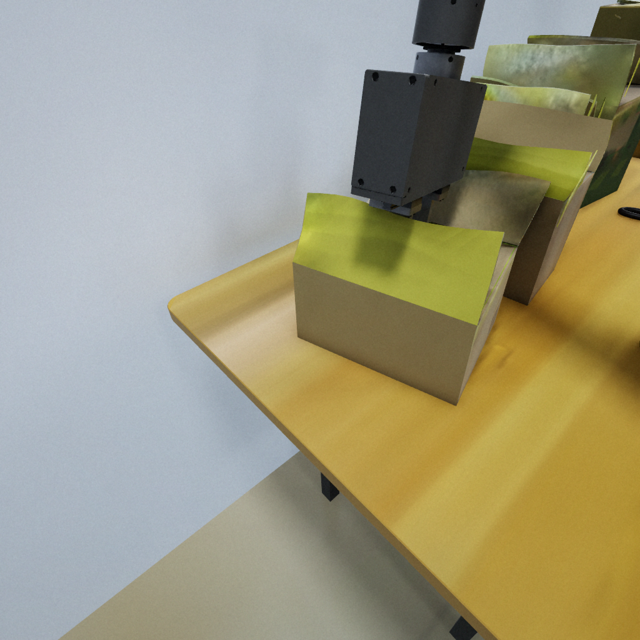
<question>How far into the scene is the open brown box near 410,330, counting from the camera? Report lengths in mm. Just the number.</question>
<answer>364</answer>
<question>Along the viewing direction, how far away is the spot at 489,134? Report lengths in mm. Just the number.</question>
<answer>533</answer>
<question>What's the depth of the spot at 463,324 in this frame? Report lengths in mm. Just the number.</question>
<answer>326</answer>
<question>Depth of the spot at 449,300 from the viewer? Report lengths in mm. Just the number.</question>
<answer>327</answer>
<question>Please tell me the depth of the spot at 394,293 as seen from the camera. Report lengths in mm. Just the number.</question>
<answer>352</answer>
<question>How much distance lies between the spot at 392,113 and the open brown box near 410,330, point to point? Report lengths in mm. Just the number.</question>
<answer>181</answer>
